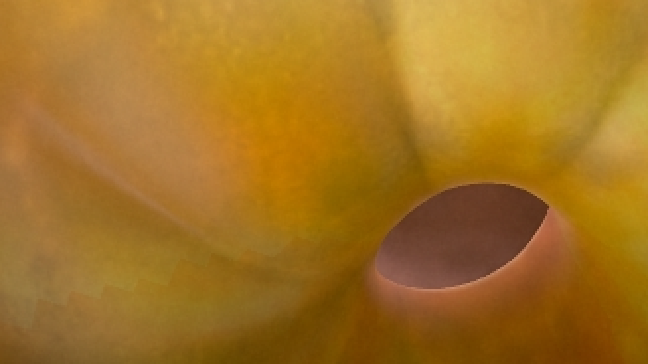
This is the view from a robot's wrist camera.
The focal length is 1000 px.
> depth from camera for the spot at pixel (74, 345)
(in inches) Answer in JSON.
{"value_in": 2.5}
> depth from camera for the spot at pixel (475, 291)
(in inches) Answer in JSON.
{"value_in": 3.9}
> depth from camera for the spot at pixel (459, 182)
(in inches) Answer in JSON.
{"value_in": 2.6}
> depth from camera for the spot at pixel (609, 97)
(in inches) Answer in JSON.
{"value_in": 2.3}
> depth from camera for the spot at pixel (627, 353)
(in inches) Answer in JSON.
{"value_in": 3.0}
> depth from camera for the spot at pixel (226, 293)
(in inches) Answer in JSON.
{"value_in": 2.4}
